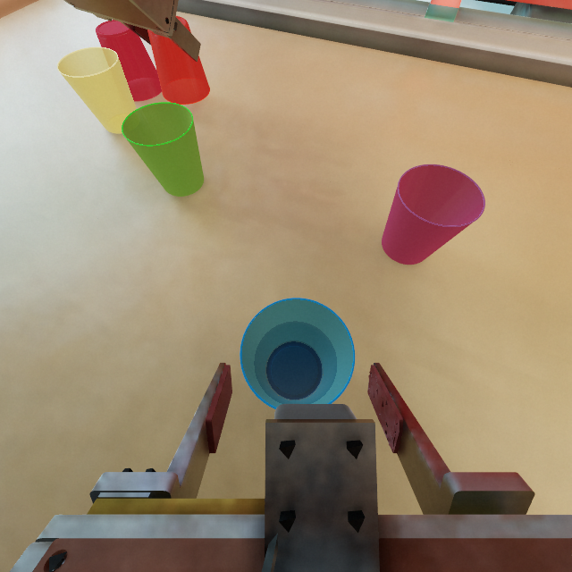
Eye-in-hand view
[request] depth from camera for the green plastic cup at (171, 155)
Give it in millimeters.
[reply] 281
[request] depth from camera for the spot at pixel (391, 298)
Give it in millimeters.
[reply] 278
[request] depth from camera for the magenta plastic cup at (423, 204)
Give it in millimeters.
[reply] 288
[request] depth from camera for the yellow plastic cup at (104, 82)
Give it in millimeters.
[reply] 338
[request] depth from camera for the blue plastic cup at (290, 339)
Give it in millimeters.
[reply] 214
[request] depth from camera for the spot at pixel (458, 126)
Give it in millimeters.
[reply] 408
